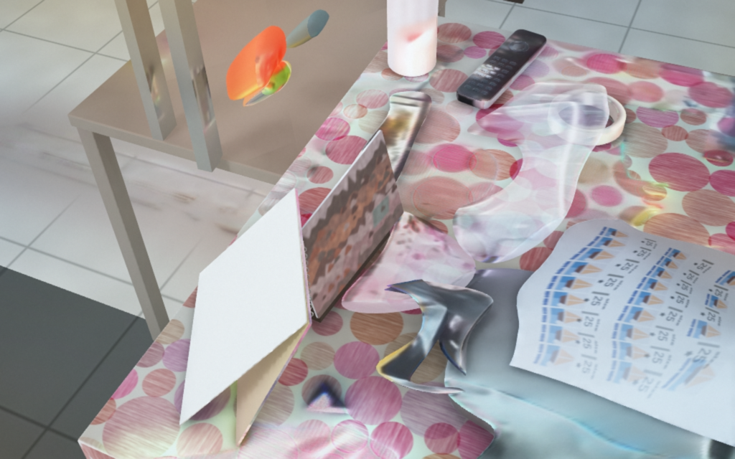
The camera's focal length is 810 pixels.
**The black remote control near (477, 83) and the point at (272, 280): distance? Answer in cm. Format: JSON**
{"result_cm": 51.5}

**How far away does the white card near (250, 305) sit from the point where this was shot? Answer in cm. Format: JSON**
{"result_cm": 76.7}

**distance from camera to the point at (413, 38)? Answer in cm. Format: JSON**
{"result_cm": 112.6}

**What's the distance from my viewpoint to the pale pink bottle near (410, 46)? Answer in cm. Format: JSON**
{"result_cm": 113.7}

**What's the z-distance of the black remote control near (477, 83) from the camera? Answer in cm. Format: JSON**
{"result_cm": 113.1}

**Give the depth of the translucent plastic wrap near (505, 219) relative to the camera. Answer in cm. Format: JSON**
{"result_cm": 95.2}

